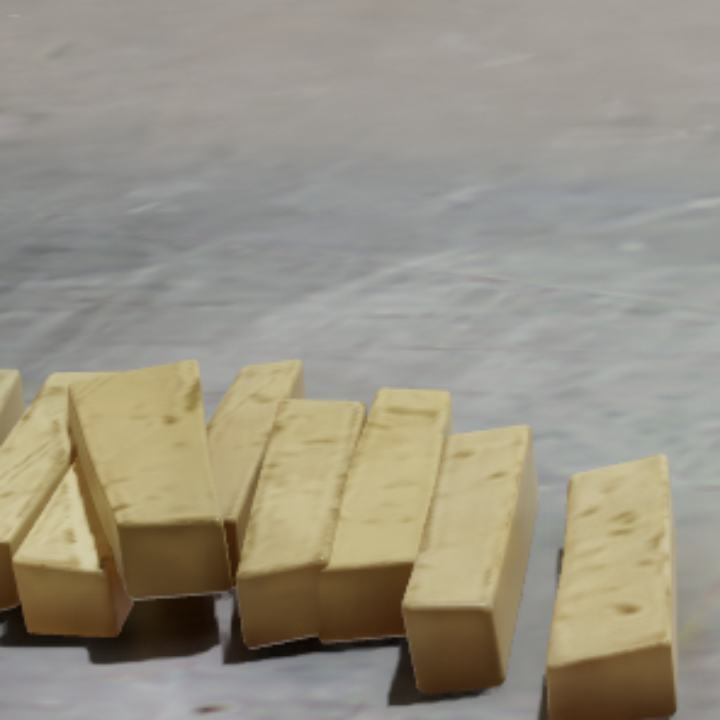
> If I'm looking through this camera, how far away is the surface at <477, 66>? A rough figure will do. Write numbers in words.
Eighty-six centimetres
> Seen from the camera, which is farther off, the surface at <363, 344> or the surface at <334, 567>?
The surface at <363, 344>
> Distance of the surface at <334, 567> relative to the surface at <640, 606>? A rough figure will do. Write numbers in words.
Four centimetres
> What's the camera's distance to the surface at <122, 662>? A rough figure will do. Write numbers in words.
Sixty-two centimetres
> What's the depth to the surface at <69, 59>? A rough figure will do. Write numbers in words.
Ninety centimetres
